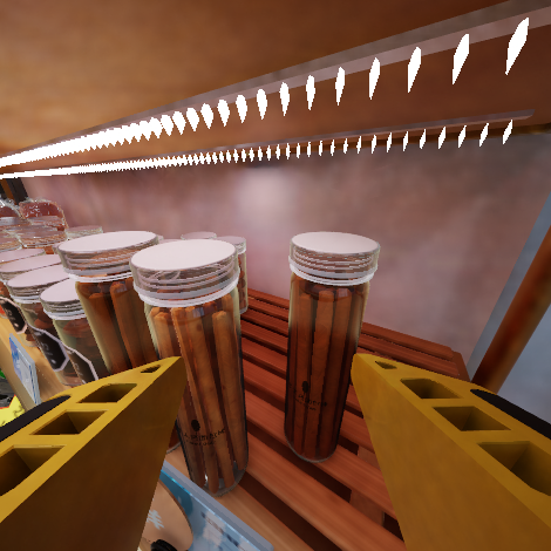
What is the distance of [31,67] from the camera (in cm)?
9.7

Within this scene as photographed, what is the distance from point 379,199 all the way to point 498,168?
131 mm

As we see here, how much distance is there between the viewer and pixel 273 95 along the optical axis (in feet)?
0.450

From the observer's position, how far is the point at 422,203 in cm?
30.9

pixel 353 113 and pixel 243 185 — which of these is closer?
pixel 353 113

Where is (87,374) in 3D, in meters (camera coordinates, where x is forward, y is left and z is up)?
(0.206, 0.194, -0.099)

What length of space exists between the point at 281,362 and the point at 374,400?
0.790ft

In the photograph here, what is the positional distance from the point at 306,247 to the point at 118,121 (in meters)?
0.217

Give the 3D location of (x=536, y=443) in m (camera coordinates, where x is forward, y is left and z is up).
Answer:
(0.045, -0.051, -0.033)

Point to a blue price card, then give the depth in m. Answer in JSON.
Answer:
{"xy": [21, 360], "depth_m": 0.244}

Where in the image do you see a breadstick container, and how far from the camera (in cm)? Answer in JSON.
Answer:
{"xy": [314, 325], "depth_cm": 13.4}

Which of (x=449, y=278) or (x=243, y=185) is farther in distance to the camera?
(x=243, y=185)

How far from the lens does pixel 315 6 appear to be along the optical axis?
0.222 ft

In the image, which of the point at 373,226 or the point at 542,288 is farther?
the point at 373,226

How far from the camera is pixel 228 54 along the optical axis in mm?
92

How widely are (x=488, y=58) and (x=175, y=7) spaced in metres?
0.143

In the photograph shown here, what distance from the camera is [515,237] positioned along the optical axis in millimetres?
279

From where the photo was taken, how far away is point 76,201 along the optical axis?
86.9 cm

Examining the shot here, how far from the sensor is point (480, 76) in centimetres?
11.9
